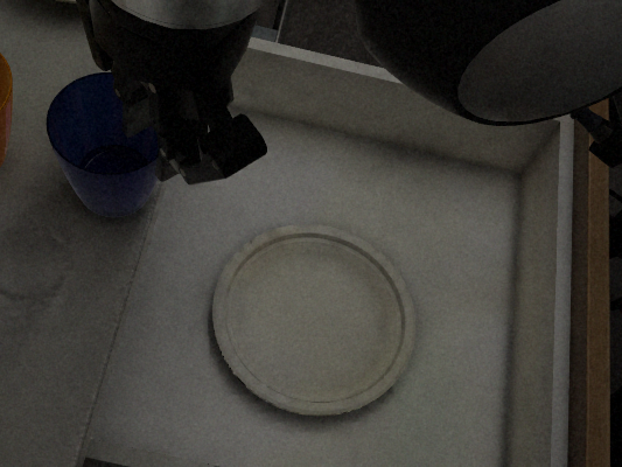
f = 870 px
Question: How far away does the plate @ <344, 326> sit from the point where this was shot? Roughly is fine.
Answer: Its depth is about 30 in.

Question: I'd like the distance from the camera to the surface at <270, 423>. Roughly is fine.
Answer: 28 in or so.

Question: Let me know the depth of the surface at <487, 199>. Roughly is fine.
Answer: That's 34 in.

Question: distance from the plate @ <344, 326> to the surface at <270, 423>? Roughly is fine.
Answer: Approximately 4 in.

Question: The surface at <600, 27> further away than the surface at <196, 91>?
Answer: No

